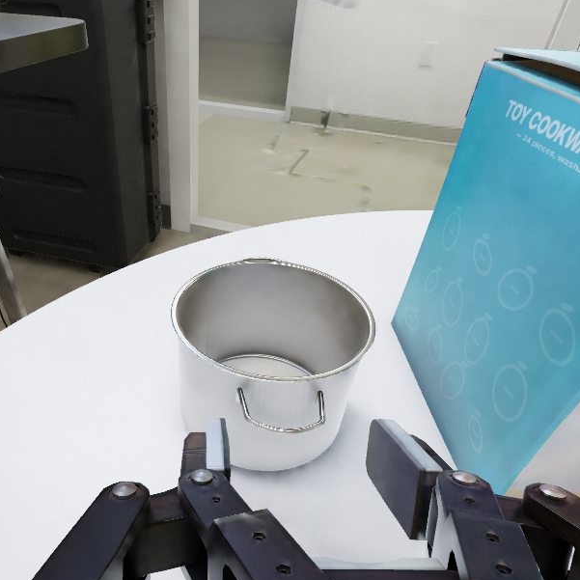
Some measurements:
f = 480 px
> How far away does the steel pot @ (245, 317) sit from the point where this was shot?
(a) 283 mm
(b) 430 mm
a
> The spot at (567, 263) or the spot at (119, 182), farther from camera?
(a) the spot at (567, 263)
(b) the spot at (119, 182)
b
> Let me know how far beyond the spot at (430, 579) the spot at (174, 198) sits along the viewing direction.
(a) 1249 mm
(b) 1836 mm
b
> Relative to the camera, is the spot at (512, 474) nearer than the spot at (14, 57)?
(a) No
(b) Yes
b
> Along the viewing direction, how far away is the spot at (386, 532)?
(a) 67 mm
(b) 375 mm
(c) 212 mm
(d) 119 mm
c
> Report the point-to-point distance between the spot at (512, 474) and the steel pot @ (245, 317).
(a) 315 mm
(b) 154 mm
b
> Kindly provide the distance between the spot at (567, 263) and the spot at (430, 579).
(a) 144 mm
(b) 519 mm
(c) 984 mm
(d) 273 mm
a
